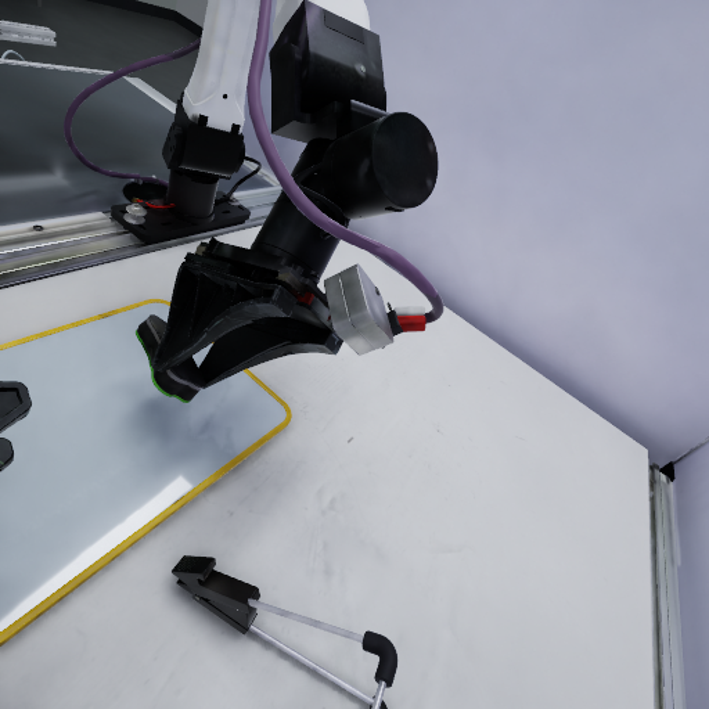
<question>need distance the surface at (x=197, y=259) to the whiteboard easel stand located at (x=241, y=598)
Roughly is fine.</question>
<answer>That's roughly 23 centimeters.</answer>
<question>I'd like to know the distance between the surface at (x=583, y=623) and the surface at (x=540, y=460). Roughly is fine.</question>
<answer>It comes to 19 centimeters.</answer>
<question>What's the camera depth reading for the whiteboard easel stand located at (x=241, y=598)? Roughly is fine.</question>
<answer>Close to 28 centimeters.</answer>
